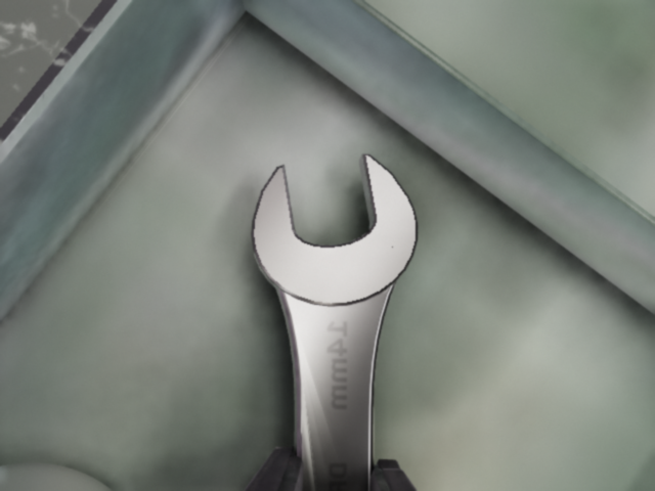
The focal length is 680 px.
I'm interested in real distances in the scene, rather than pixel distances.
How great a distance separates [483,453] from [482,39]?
98 millimetres

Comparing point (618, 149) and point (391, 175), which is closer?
point (391, 175)

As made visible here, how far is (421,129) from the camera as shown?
0.494ft

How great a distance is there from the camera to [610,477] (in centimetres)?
15.8

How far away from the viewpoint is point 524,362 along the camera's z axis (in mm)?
158

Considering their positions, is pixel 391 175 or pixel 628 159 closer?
pixel 391 175

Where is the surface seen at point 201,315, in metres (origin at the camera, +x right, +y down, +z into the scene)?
(-0.029, 0.016, 0.155)

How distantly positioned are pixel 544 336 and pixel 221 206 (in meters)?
0.082

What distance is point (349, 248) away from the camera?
137 mm

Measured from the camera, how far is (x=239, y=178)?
157 millimetres

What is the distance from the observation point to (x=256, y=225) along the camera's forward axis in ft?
0.448

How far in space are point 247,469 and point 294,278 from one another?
49mm

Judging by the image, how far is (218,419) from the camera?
153mm

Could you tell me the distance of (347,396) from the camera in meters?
0.133

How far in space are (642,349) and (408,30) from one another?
0.309 ft

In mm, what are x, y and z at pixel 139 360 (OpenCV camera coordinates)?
(-43, 26, 153)
